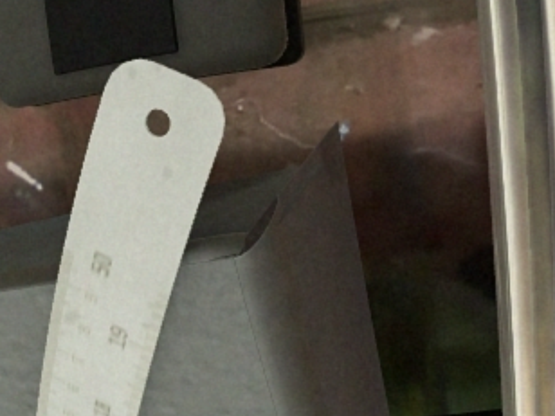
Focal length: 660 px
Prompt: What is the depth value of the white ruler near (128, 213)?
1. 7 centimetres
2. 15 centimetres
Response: 2

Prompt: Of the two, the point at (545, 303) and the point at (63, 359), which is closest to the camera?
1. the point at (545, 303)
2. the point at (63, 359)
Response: 1

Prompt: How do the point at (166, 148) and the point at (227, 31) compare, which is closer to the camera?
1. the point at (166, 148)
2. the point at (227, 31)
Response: 1

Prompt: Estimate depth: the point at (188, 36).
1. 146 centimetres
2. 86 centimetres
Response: 2

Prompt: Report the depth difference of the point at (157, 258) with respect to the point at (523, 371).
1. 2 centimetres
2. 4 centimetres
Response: 2

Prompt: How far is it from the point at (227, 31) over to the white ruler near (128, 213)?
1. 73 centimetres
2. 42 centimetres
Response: 1

